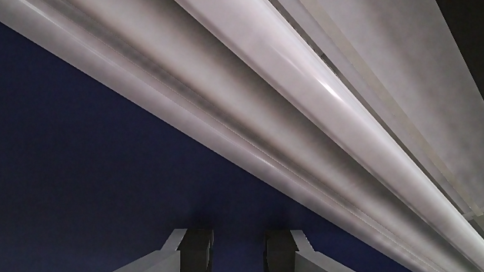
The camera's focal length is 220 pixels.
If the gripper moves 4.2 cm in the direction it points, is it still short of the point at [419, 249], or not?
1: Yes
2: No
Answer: 2
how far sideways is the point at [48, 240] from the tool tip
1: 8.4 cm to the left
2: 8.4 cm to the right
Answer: 1
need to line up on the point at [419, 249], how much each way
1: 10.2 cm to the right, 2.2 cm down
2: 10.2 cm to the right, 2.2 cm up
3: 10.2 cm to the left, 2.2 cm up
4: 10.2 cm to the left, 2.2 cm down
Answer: 1
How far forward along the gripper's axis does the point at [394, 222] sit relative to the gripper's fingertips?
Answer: 1.5 cm
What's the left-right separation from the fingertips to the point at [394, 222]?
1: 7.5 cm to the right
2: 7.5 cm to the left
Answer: 1
